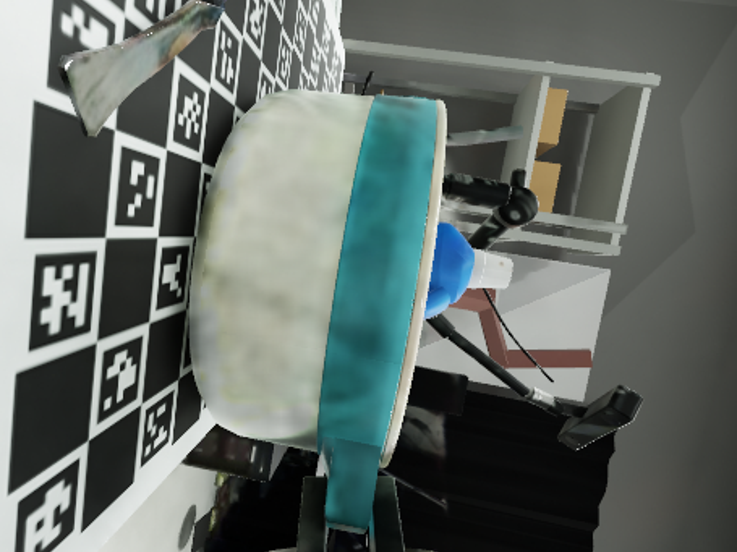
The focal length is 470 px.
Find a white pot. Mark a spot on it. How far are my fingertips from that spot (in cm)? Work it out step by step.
Where the fingertips would meet: at (347, 506), depth ≈ 14.5 cm
White pot: at (323, 185), depth ≈ 11.5 cm
Forward = object depth - fingertip depth = 11.5 - 14.5 = -3.0 cm
Right of the fingertips ≈ -0.7 cm
Down from the fingertips ≈ -9.3 cm
Total distance = sqrt(forward^2 + right^2 + down^2) = sqrt((-3.0)^2 + (-0.7)^2 + (-9.3)^2) = 9.8 cm
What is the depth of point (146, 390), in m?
0.115
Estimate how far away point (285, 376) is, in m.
0.119
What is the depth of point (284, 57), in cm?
18.9
